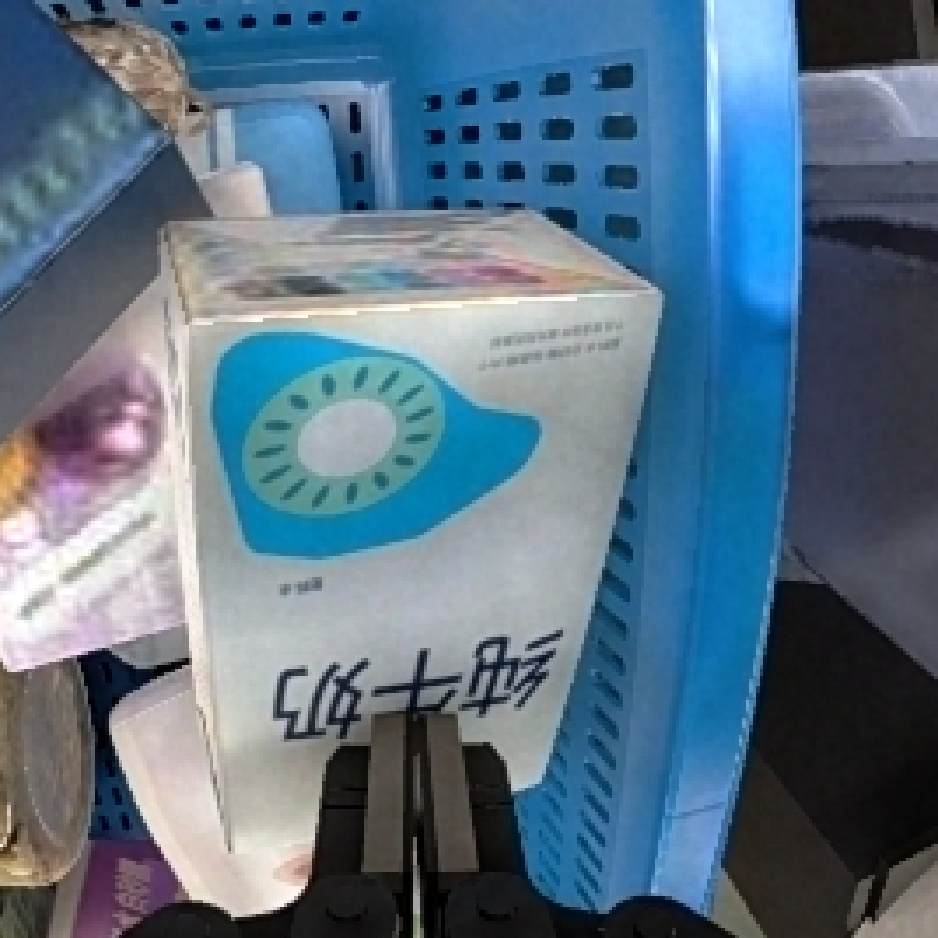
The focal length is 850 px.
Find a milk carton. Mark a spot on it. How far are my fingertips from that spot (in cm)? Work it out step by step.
Where the fingertips would meet: pixel (414, 781), depth ≈ 12.5 cm
Milk carton: pixel (418, 491), depth ≈ 11.1 cm
Forward = object depth − fingertip depth = 11.1 − 12.5 = -1.4 cm
Right of the fingertips ≈ 0.0 cm
Down from the fingertips ≈ -5.0 cm
Distance = √(forward² + right² + down²) = √((-1.4)² + 0.0² + (-5.0)²) = 5.2 cm
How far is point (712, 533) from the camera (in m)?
0.12
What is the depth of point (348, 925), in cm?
8.3
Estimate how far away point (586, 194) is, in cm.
13.2
